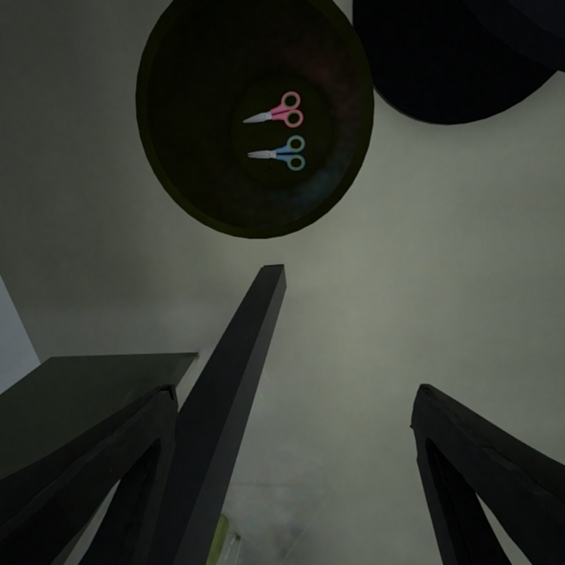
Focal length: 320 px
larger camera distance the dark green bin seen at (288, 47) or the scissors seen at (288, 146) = scissors
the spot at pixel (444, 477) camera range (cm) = 7.7
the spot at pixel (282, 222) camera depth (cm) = 45.7
